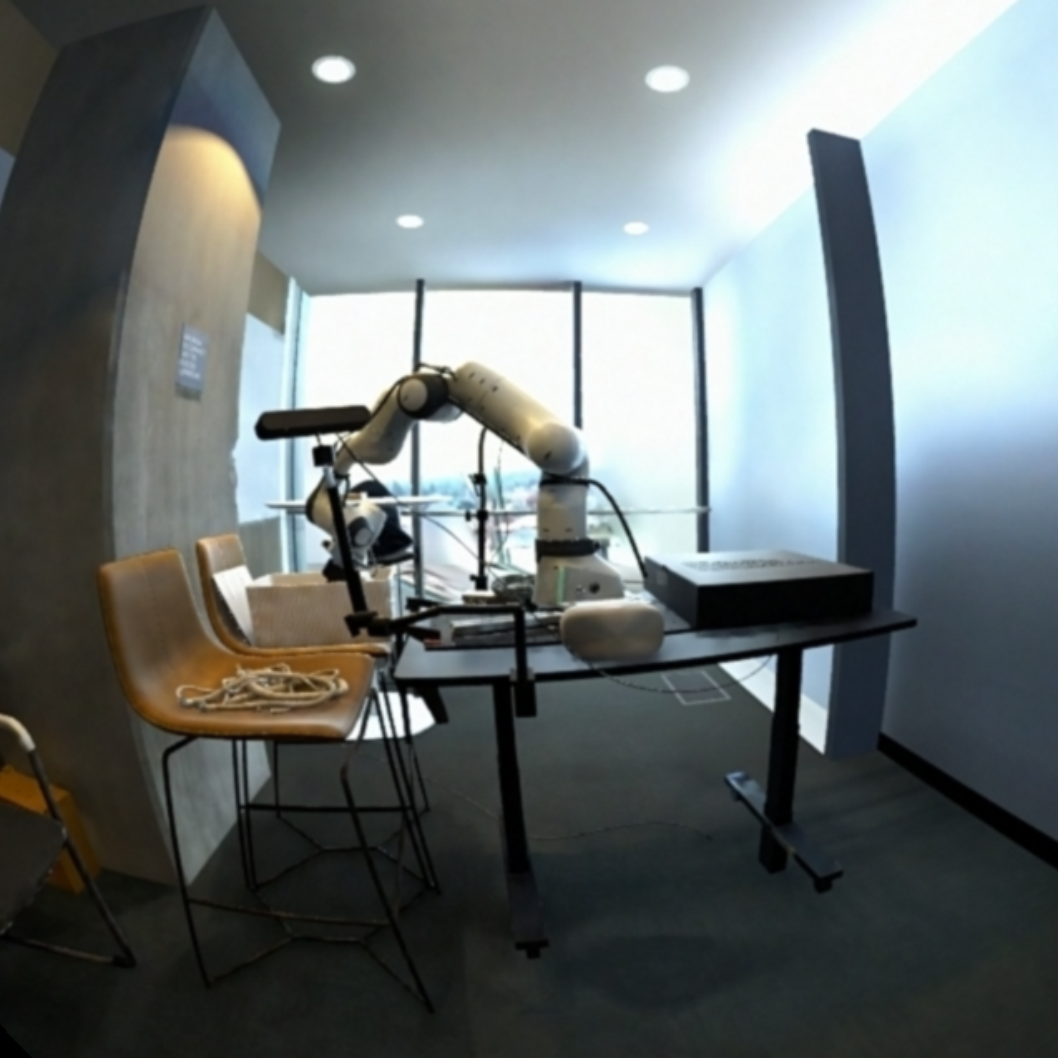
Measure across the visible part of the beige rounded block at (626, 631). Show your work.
True size ≈ 18.3 cm
Endpoints: (561, 631), (663, 631)
Size in the image = 663 - 561 = 102 px
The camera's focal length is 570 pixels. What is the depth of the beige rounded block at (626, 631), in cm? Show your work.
Distance = focal length * true size / size in the image = 570 * 18.3 / 102 = 102.3 cm
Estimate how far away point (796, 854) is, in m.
1.152
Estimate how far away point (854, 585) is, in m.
1.171
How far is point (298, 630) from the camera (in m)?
1.208
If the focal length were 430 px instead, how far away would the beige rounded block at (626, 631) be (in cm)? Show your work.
Distance = focal length * true size / size in the image = 430 * 18.3 / 102 = 77.1 cm
